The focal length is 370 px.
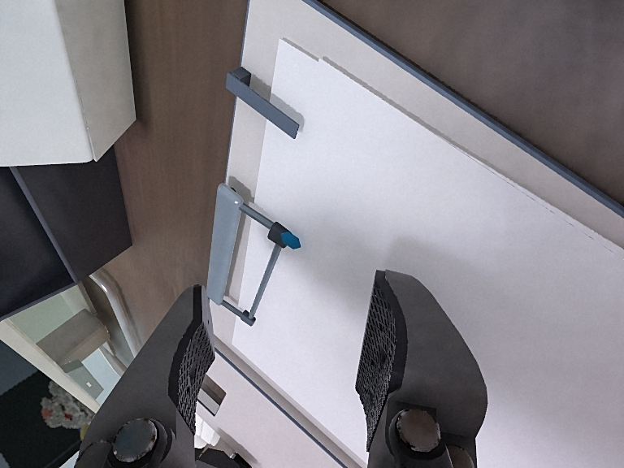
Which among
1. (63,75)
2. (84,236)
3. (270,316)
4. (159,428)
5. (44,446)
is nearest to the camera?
(159,428)

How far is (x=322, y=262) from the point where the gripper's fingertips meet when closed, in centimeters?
1.5

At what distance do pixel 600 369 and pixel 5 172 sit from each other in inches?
8.79

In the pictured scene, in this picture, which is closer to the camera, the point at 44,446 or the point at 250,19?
the point at 250,19

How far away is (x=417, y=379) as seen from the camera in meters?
0.07

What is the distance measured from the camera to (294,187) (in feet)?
0.38

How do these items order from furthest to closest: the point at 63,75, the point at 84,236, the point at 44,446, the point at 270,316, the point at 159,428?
the point at 44,446
the point at 84,236
the point at 270,316
the point at 63,75
the point at 159,428

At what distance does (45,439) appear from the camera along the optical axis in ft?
1.82

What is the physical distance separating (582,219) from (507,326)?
3.7 cm

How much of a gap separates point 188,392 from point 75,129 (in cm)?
9.4

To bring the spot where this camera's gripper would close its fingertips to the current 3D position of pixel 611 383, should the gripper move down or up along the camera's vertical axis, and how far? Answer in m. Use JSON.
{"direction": "down", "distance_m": 0.018}

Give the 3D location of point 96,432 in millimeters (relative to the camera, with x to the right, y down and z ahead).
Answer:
(-48, 44, 82)

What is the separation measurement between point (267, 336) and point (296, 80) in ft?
0.49

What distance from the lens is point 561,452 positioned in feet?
0.38

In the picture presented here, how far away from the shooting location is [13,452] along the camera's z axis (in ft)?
1.62

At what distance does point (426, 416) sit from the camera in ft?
0.23

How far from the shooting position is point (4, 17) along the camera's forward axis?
9.1cm

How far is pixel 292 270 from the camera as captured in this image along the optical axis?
14.7cm

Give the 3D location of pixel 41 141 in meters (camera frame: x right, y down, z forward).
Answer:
(-0.091, -0.031, 0.125)

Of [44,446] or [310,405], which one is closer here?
[310,405]

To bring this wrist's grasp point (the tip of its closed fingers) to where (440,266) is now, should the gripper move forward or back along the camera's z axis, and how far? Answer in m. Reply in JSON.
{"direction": "back", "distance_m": 0.024}

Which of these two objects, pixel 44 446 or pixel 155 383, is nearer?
pixel 155 383

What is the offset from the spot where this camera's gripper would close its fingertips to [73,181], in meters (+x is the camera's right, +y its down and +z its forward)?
(-0.109, -0.043, 0.057)

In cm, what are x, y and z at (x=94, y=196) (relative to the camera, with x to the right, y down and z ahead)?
(-11.7, -2.0, 20.0)

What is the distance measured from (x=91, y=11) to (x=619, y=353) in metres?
0.16

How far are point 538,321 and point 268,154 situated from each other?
3.39 inches

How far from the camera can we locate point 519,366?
4.08 inches
